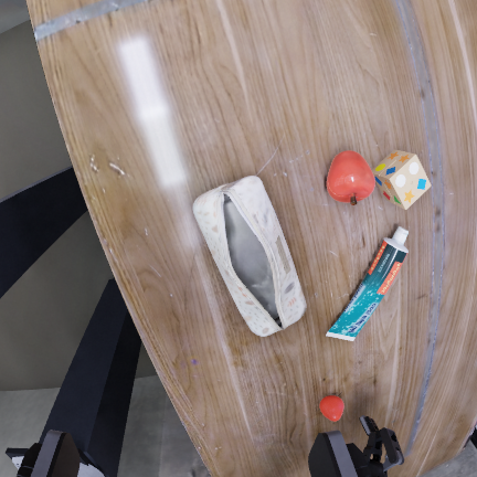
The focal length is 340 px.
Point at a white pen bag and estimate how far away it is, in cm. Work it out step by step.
Pixel: (275, 286)
Endpoints: (219, 271), (286, 241)
Span in pixels = √((286 − 219)² + (271 − 241)²) = 73 px
True span ≈ 8.9 cm
Distance = focal length × true span / span in pixels = 340 × 8.9 / 73 = 41.5 cm
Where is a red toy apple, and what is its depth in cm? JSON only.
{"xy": [346, 175], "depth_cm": 32.8}
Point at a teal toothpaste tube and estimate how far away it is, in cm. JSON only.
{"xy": [356, 314], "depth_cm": 42.0}
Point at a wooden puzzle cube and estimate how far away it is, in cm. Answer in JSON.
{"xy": [405, 168], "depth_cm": 32.9}
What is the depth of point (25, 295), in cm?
141.4
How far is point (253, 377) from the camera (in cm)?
48.1
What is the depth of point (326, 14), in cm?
31.8
